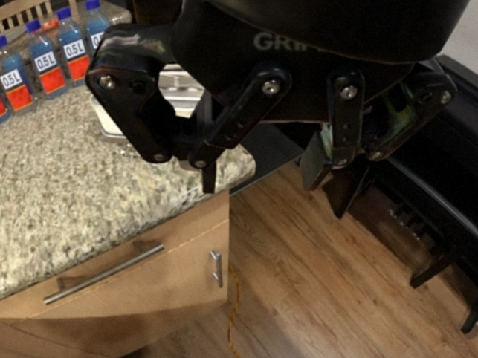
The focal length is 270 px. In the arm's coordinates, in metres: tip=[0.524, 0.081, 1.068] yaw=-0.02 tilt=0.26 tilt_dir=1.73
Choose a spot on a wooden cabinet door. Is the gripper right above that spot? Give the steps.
Wooden cabinet door: pixel (123, 300)
Where the gripper would land: (231, 342)
Error right in the picture ≈ -0.224 m
Error up in the picture ≈ 0.023 m
Picture right, in the arm's axes = (cos(yaw), sin(yaw)) = (cos(-0.02), sin(-0.02)) = (1.000, -0.020)
Picture up, in the arm's axes = (-sin(yaw), cos(yaw)) = (0.020, 1.000)
Move = error right · picture right + error up · picture up = -0.224 · (1.000, -0.020) + 0.023 · (0.020, 1.000) = (-0.224, 0.027) m
New position = tip + move = (0.524, 0.081) + (-0.224, 0.027) = (0.300, 0.108) m
Distance to move = √((-0.224)² + 0.027²) = 0.226 m
Lined up (within 0.02 m)? 0.226 ≥ 0.02, so no
